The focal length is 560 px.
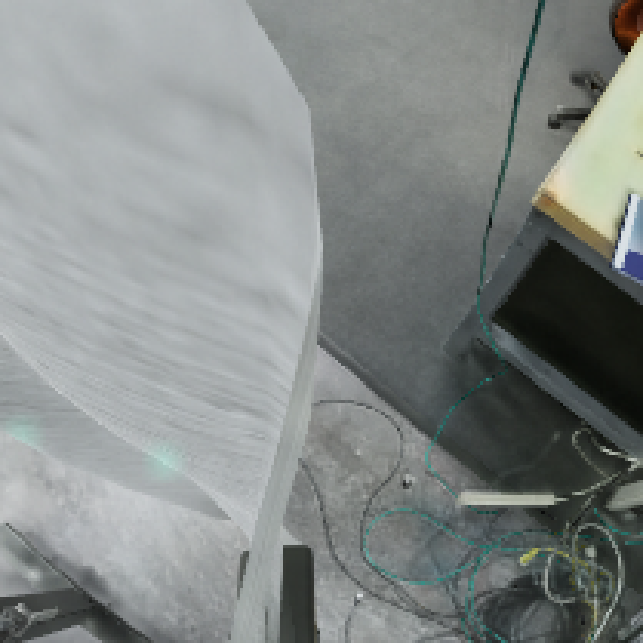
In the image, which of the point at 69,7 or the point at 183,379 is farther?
the point at 183,379

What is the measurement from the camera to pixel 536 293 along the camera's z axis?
1234 millimetres

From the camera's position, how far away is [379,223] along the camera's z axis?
175.8 centimetres

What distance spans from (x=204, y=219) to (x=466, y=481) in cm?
155.0

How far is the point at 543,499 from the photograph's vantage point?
4.574 feet

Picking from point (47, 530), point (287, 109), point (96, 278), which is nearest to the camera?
point (287, 109)

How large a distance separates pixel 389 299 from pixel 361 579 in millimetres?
806

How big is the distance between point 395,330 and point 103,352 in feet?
5.177

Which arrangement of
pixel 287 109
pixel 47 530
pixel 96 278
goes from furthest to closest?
1. pixel 47 530
2. pixel 96 278
3. pixel 287 109

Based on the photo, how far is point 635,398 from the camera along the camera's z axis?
124.1cm

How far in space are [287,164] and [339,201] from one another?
1.805 metres

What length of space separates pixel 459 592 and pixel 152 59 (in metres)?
1.560

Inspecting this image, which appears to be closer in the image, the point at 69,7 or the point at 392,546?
the point at 69,7

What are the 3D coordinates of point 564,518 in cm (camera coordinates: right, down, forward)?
(67.1, 58.4, 141.7)

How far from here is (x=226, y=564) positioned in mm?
1350

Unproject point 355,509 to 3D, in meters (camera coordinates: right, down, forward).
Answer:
(0.092, 0.500, 1.423)

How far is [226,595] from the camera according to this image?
1318mm

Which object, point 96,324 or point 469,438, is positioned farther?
point 469,438

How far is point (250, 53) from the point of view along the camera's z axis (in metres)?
0.017

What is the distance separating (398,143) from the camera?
1.890m

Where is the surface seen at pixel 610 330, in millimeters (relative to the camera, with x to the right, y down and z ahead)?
(640, 51, 1134)

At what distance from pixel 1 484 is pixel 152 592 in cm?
51.5

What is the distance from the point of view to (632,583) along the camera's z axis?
4.375 feet
